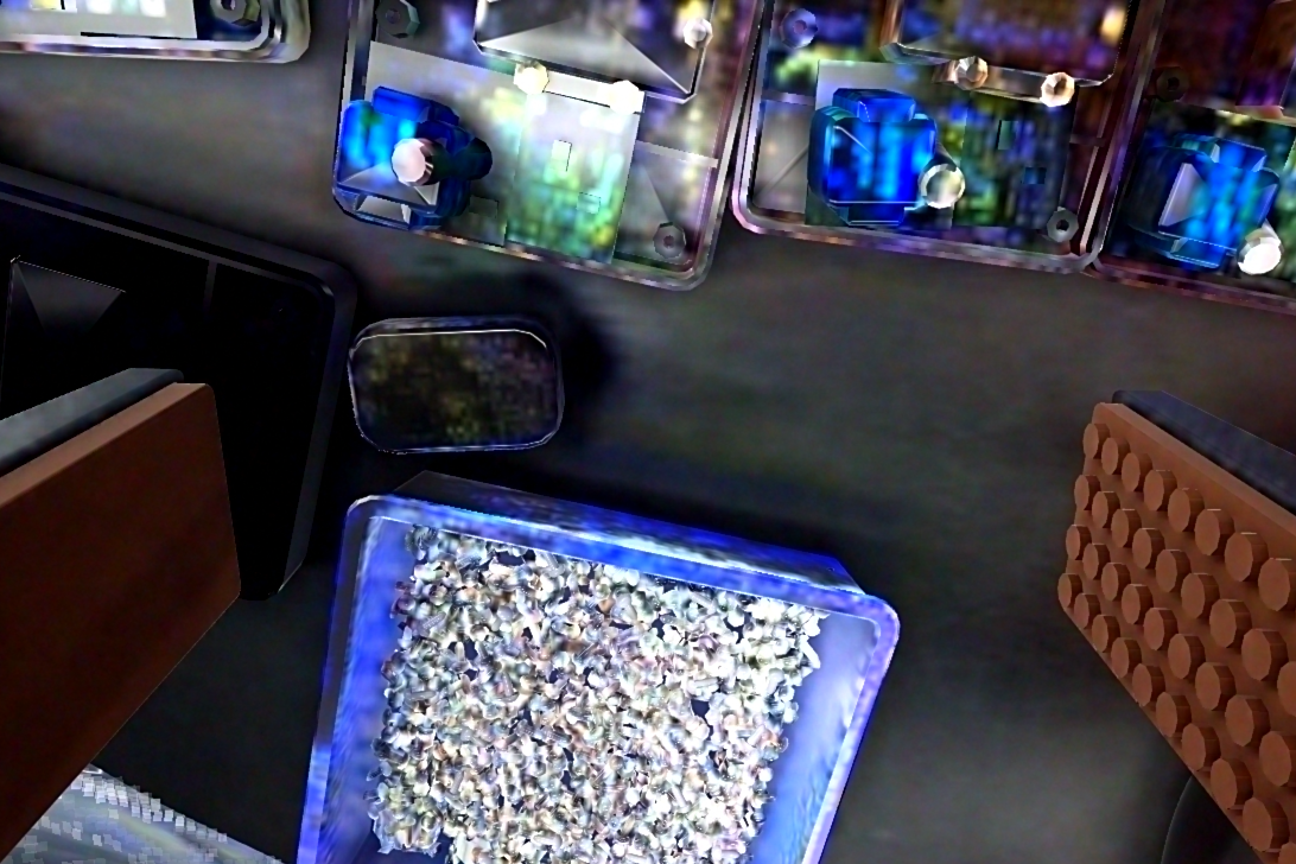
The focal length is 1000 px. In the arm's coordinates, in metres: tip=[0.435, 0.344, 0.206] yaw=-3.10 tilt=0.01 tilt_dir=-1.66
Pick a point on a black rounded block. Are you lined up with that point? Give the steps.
Black rounded block: at (472, 404)
Going straight down, the gripper lands at: (662, 279)
Offset right in the image: about -0.039 m
Offset up in the image: about -0.025 m
Image right, in the arm's axes = (cos(yaw), sin(yaw)) = (cos(-3.10), sin(-3.10)) = (-0.999, -0.042)
Image up, in the arm's axes = (-sin(yaw), cos(yaw)) = (0.042, -0.999)
Move = offset right * image right + offset up * image up = -0.039 * (-0.999, -0.042) + (-0.025) * (0.042, -0.999) = (0.038, 0.027) m
Goal = tip + move = (0.435, 0.344) + (0.038, 0.027) = (0.473, 0.371) m
Distance to move = sqrt(0.038^2 + 0.027^2) = 0.047 m
Lined up (within 0.02 m)? 0.047 >= 0.02, so no
